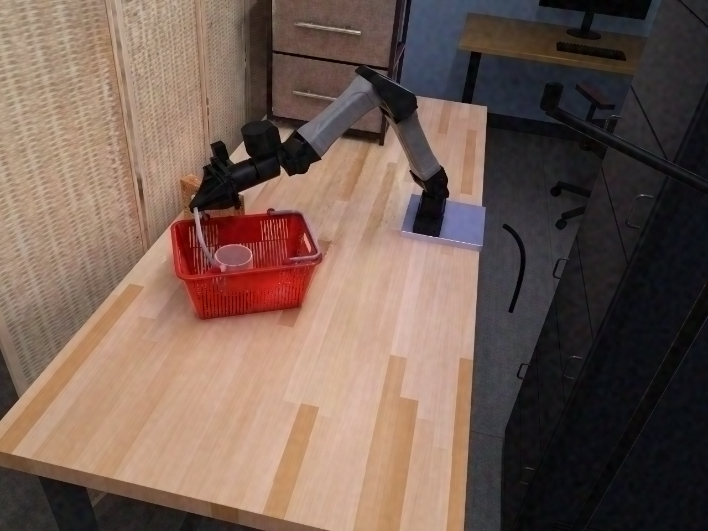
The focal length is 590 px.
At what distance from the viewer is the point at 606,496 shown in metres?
1.370

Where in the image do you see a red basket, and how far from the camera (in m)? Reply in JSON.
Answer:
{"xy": [247, 281], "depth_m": 1.148}

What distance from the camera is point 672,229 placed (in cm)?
96.6

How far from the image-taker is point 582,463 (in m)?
1.324

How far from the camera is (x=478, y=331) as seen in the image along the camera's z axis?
241.9cm

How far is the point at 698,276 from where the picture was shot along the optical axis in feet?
3.291

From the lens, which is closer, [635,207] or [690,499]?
[635,207]

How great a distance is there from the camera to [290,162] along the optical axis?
4.010 feet

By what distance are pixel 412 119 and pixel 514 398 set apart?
1.235 m

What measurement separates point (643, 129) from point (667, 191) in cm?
21.8

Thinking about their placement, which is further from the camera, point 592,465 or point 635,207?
point 592,465

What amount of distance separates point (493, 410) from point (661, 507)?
2.520 ft

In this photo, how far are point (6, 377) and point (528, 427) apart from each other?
1714 mm

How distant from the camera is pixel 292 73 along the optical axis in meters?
1.859

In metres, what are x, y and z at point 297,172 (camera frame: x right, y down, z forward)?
(-0.117, -0.194, 1.239)

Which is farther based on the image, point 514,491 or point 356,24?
point 356,24

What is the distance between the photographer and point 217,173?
1187 millimetres

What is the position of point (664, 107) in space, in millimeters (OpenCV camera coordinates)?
(532, -271, 1017)
